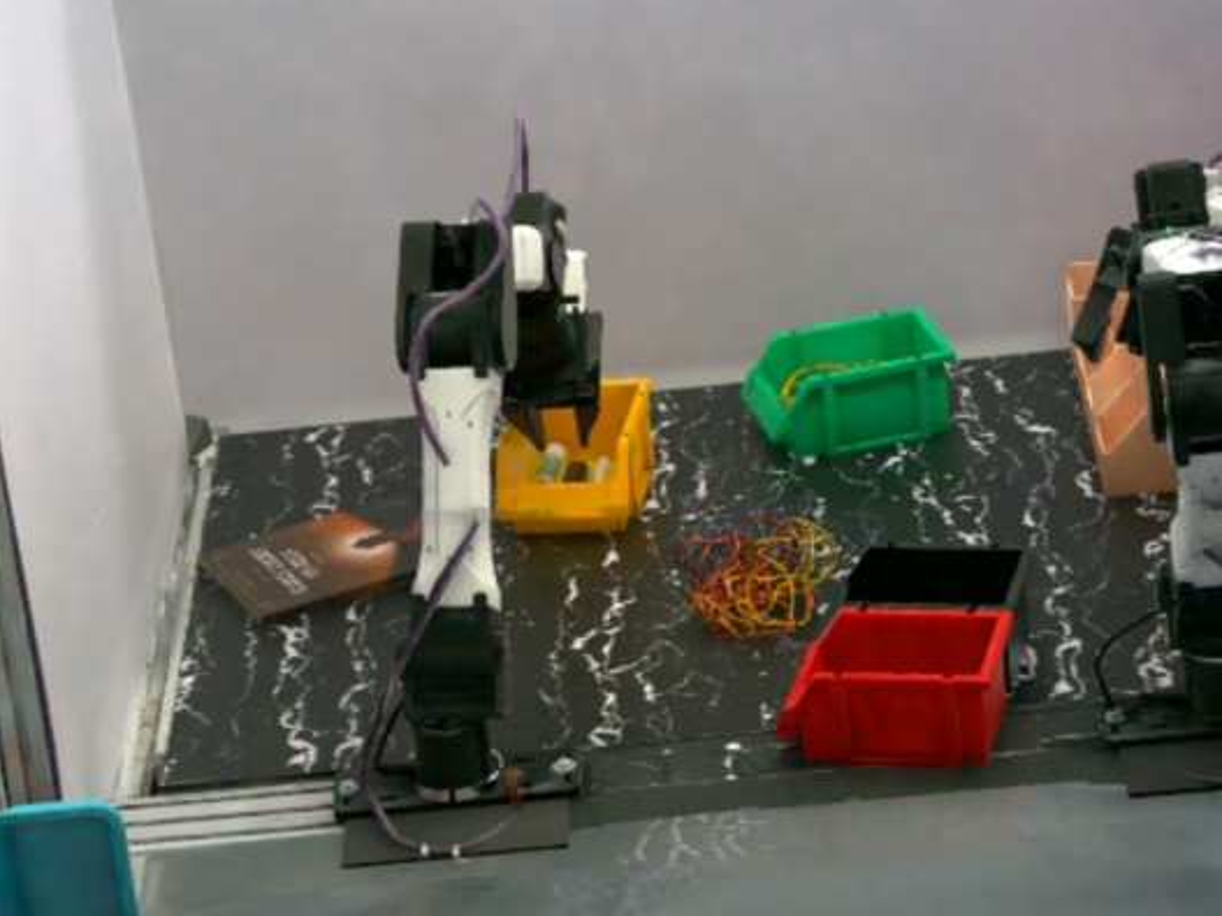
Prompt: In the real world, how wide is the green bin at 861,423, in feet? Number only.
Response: 0.6

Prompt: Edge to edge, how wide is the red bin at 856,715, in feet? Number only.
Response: 0.6

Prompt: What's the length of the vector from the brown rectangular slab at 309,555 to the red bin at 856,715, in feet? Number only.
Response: 2.2

